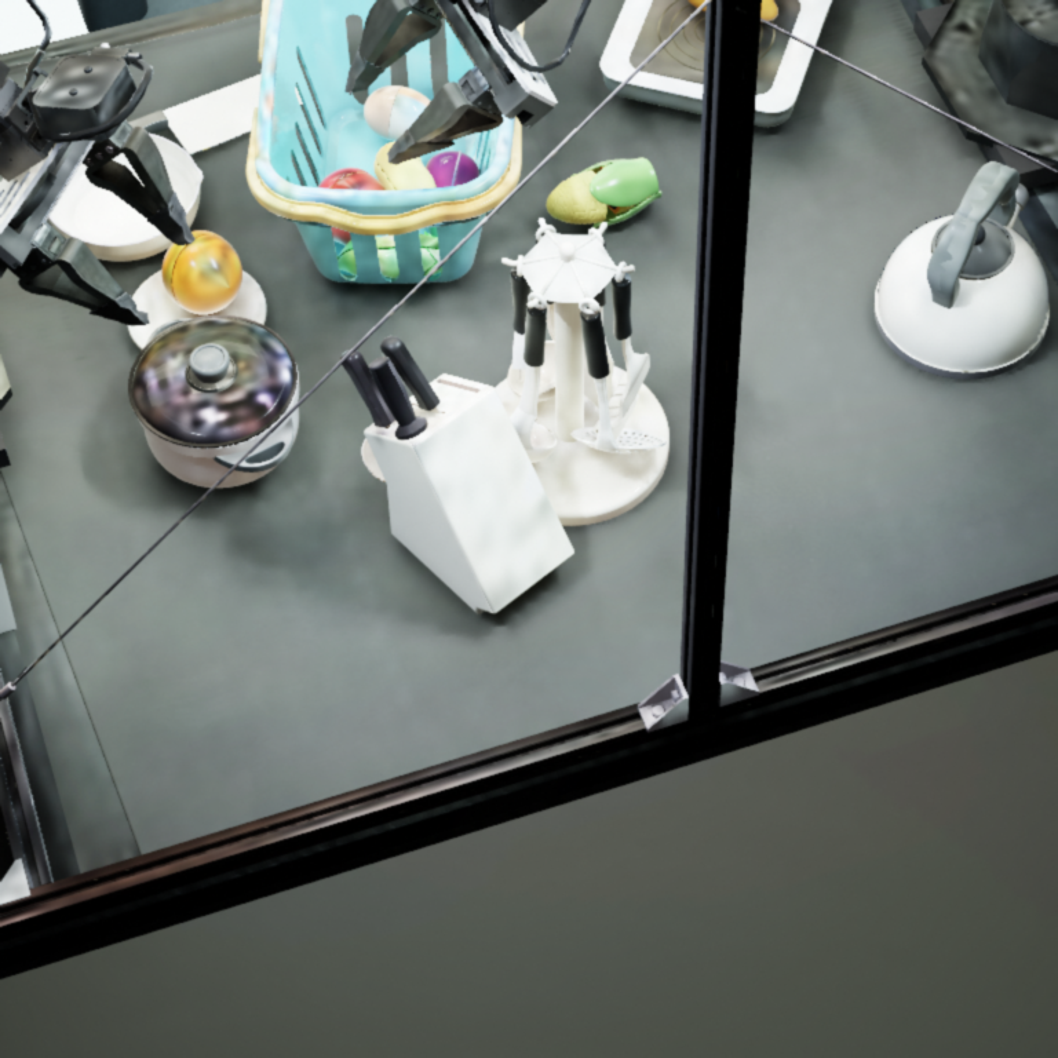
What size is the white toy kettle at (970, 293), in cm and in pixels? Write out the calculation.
Real span ≈ 12.0 cm
Opposite edges: (901, 357), (1027, 242)
Apparent span = √((1027 - 901)² + (357 - 242)²) = 171 px
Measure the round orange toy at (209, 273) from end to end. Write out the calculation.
Real span ≈ 5.6 cm
Opposite edges: (179, 304), (234, 249)
Apparent span = √((234 - 179)² + (304 - 249)²) = 78 px
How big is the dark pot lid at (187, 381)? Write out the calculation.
Real span ≈ 11.7 cm
Opposite edges: (128, 381), (297, 381)
Apparent span = 297 - 128 = 169 px
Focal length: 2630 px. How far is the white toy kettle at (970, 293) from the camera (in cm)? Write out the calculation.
Distance = focal length · real span / apparent span = 2630 · 12.0 / 171 = 184.6 cm
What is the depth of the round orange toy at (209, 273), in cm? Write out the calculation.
Distance = focal length · real span / apparent span = 2630 · 5.6 / 78 = 188.8 cm
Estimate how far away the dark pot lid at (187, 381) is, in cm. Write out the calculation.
Distance = focal length · real span / apparent span = 2630 · 11.7 / 169 = 182.1 cm
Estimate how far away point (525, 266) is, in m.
1.692
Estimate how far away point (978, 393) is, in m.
1.867
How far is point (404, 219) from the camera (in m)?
1.800
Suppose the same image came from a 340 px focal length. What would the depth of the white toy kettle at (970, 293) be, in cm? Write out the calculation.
Distance = focal length · real span / apparent span = 340 · 12.0 / 171 = 23.9 cm
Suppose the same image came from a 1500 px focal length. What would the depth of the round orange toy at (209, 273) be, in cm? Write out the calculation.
Distance = focal length · real span / apparent span = 1500 · 5.6 / 78 = 107.7 cm
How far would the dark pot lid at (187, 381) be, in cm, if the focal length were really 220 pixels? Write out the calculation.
Distance = focal length · real span / apparent span = 220 · 11.7 / 169 = 15.2 cm
